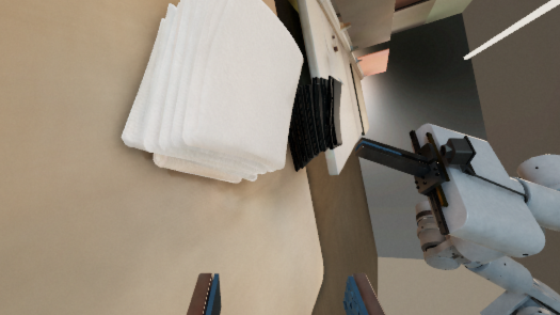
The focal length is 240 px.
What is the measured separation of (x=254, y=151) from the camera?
21.8 centimetres

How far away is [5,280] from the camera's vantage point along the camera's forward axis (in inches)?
4.82

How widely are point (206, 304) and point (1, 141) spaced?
0.466ft

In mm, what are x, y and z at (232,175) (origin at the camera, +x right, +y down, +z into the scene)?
(-62, 19, 295)

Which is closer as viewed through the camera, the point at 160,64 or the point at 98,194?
the point at 98,194

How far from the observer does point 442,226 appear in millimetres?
300

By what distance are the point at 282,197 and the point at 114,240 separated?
31.3cm

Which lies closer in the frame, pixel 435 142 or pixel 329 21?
pixel 435 142

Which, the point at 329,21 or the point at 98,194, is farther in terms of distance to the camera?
the point at 329,21

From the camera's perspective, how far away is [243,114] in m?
0.207

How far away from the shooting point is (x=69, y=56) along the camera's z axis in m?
0.151

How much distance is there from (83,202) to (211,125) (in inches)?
3.92

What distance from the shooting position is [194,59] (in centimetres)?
18.5

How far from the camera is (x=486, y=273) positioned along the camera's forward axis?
2.074 ft

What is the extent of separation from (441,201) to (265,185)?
23.5 centimetres

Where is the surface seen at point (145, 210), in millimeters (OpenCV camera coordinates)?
(-115, 43, 200)

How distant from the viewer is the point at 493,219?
0.933 ft
